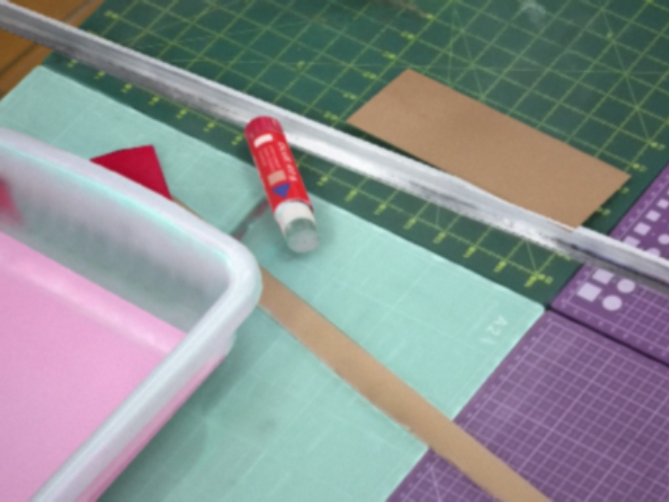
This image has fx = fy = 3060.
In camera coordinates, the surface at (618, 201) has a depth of 218 cm.
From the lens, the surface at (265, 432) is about 205 cm away.
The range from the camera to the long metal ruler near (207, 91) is 226 cm.
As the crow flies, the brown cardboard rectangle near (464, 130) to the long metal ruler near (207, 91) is 19 cm.
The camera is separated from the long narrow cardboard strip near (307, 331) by 210 cm.
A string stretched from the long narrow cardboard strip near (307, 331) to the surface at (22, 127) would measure 30 cm.
